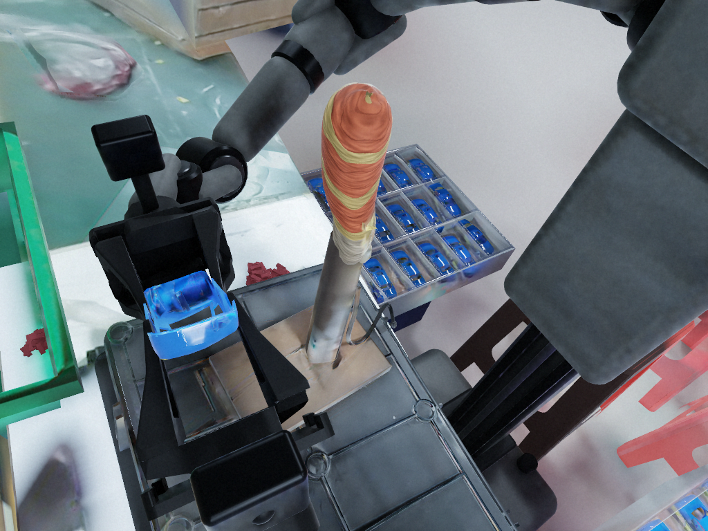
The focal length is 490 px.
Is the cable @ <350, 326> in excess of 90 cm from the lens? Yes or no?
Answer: no
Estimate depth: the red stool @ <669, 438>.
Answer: 127.2 cm
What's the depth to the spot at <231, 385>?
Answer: 44.5 cm
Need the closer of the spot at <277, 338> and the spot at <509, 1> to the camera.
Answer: the spot at <509, 1>
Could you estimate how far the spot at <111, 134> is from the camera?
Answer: 35.1 cm
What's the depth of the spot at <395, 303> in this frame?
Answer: 113.8 cm
